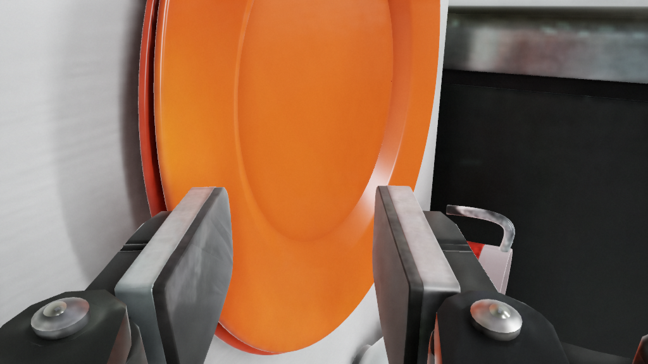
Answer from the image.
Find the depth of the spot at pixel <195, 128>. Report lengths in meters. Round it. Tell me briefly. I'd estimate 0.12 m.
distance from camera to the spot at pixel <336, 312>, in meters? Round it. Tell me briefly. 0.24 m.
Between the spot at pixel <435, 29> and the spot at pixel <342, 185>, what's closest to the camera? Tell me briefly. The spot at pixel <342, 185>, it seems.
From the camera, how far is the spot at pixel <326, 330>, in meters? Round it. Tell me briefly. Somewhere near 0.23 m.
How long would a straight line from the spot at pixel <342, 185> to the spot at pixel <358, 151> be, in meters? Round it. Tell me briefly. 0.03 m or so.
